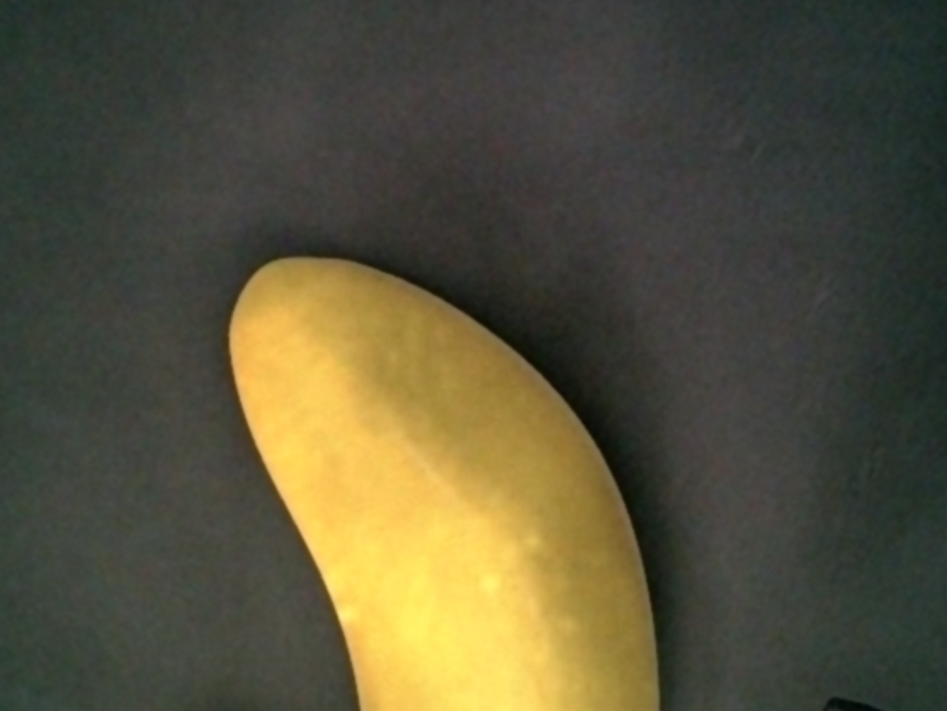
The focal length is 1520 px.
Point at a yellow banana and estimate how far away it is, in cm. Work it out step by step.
Location: (386, 414)
Opposite edges: (311, 551), (594, 443)
Span in pixels = sqrt((594 - 311)^2 + (551 - 443)^2) = 303 px
Actual span ≈ 2.7 cm
Depth = focal length * actual span / span in pixels = 1520 * 2.7 / 303 = 13.5 cm
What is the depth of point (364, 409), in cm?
12.7
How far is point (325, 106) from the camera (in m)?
0.144
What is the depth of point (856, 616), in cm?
16.3
